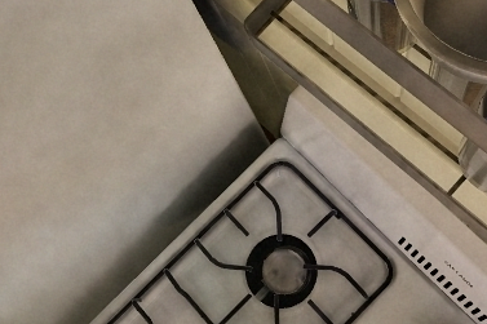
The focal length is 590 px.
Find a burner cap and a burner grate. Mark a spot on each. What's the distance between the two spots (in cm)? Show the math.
Burner cap: at (292, 275), depth ≈ 81.0 cm
Burner grate: at (315, 309), depth ≈ 75.7 cm
Difference in the image plane ≈ 4.1 cm
Depth difference = 81.0 - 75.7 = 5.3 cm
Straight-line distance = √(difference in the image plane² + depth difference²) = √(4.1² + 5.3²) = 6.7 cm
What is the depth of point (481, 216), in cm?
59.5
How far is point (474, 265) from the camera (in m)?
0.673
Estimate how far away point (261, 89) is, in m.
1.195
